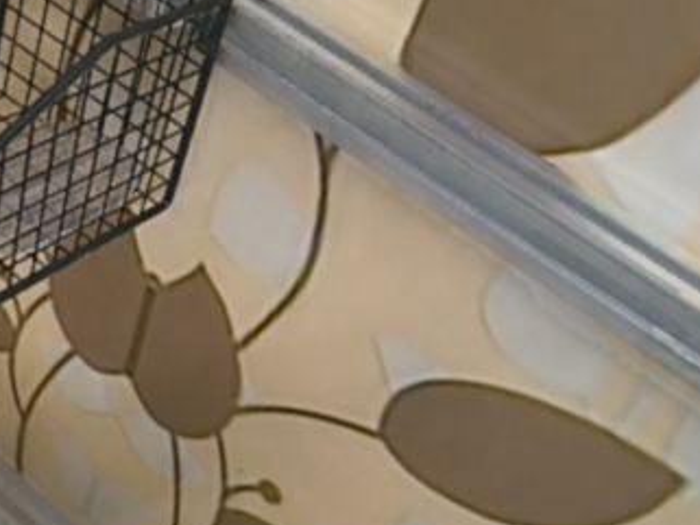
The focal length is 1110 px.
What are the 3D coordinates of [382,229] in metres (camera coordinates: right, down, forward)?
(0.014, -0.015, 0.513)

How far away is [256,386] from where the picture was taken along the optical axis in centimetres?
61.4

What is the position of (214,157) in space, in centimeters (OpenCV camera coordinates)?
(-6.8, -5.2, 55.4)

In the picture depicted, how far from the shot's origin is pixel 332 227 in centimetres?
53.0

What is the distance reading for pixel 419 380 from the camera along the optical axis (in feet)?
1.78

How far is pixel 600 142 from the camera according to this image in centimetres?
43.4

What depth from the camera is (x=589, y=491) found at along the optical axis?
20.15 inches

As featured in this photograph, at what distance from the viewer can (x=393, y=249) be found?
0.51 m

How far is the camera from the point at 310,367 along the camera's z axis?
0.58 meters

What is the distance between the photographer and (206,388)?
641mm

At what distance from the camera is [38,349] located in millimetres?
724
